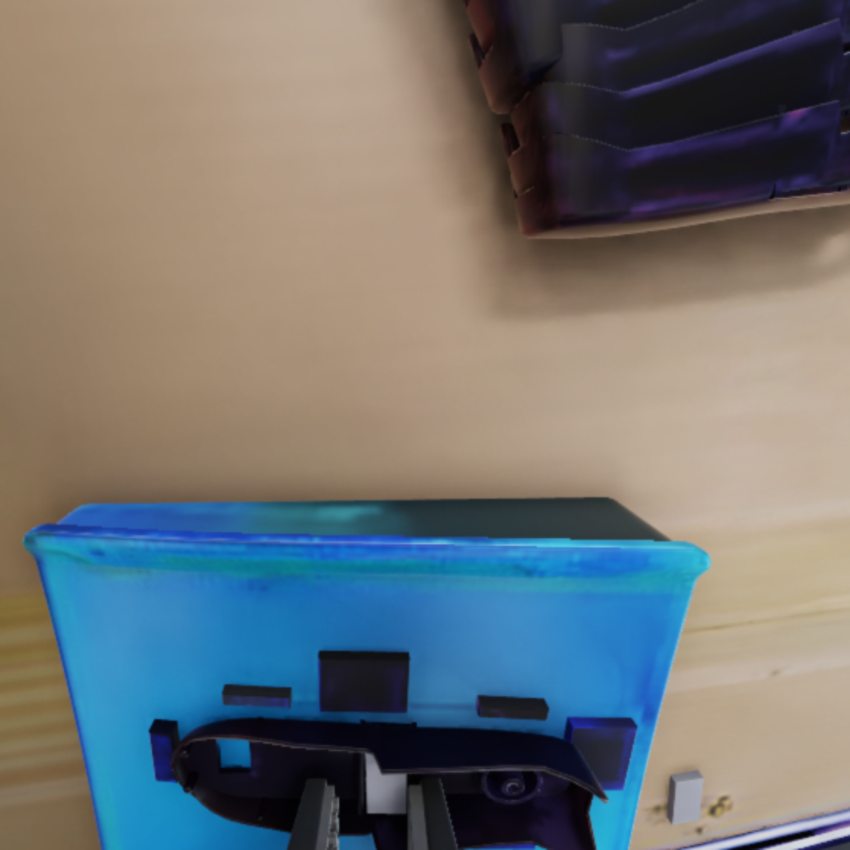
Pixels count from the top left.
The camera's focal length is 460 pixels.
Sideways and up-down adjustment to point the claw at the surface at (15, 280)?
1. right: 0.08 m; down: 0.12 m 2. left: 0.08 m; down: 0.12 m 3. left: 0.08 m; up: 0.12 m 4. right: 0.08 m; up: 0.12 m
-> 3. left: 0.08 m; up: 0.12 m
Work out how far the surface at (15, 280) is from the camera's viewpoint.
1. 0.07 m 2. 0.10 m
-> 2. 0.10 m
